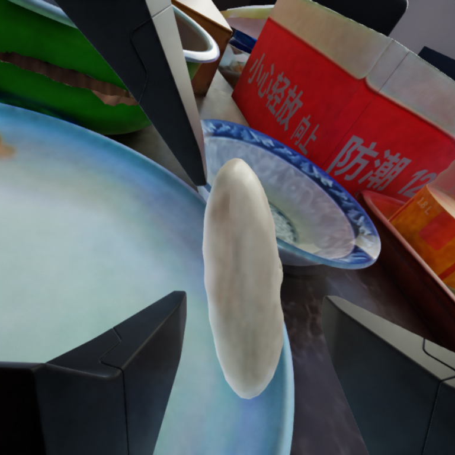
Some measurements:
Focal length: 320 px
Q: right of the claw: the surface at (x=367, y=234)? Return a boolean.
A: True
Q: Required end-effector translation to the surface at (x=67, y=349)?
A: 7.7 centimetres to the left, 3.1 centimetres down and 1.9 centimetres forward to get there.
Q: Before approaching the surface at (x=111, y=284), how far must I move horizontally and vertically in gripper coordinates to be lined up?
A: The in-plane displacement from the gripper axis to the surface at (x=111, y=284) amounts to 7.0 centimetres to the left and 1.9 centimetres down.
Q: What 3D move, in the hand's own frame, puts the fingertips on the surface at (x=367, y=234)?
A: The hand-frame displacement from the fingertips to the surface at (x=367, y=234) is 10.5 centimetres to the right, 2.0 centimetres down and 15.7 centimetres forward.
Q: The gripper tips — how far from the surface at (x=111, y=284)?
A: It measures 9.3 centimetres.
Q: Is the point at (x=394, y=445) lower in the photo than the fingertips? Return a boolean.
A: True.
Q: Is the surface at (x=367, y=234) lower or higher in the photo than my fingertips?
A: The surface at (x=367, y=234) is higher in the photo.
